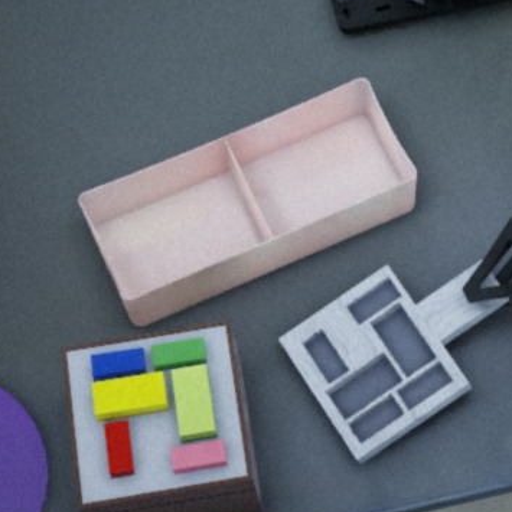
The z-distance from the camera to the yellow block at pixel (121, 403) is five feet.
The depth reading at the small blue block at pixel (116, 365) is five feet.
